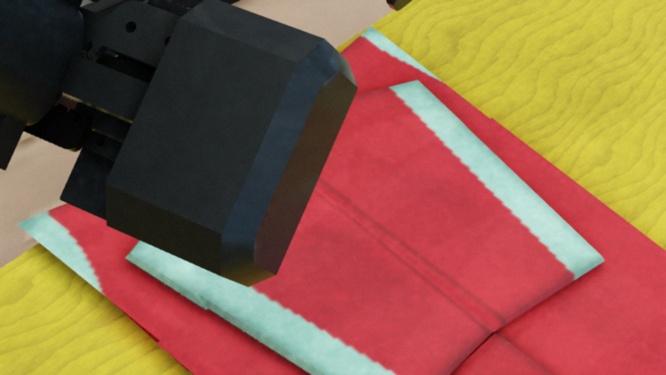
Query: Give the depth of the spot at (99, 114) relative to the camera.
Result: 379 millimeters
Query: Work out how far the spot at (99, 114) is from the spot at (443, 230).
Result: 175 millimeters
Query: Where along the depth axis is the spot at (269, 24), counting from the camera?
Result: 358 millimeters
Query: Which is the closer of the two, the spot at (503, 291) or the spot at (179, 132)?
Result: the spot at (179, 132)
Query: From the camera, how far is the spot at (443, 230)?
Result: 520 millimeters
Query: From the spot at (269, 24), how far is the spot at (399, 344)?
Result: 156 millimeters
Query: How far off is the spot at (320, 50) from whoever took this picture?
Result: 352 millimeters
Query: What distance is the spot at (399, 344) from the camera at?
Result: 480 millimeters
